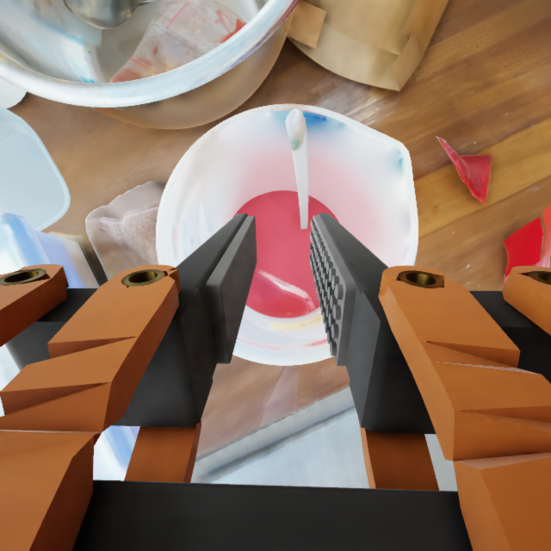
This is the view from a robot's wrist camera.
What's the depth to the red sachet at [477, 176]?
(1) 23.0 centimetres
(2) 34.8 centimetres
(1)
Looking at this photo, is the spot at pixel [56, 47] or the stirring spoon at [297, 130] farther from where the picture was taken?
(1) the spot at pixel [56, 47]
(2) the stirring spoon at [297, 130]
(1)
Estimate depth: the spot at pixel [182, 233].
(1) 30.1 centimetres
(2) 8.5 centimetres
(3) 19.8 centimetres
(4) 13.0 centimetres
(4)
Quick one: depth of the spot at pixel [242, 343]?
(1) 11.6 centimetres
(2) 6.4 centimetres
(1)
how far the red sachet at [477, 176] from the stirring spoon at [297, 130]
(1) 65.5 centimetres
(2) 36.5 centimetres
(3) 20.4 centimetres
(4) 117.6 centimetres
(3)
Compute the depth of the spot at pixel [244, 162] in camera coordinates.
(1) 14.2 centimetres
(2) 7.3 centimetres
(1)
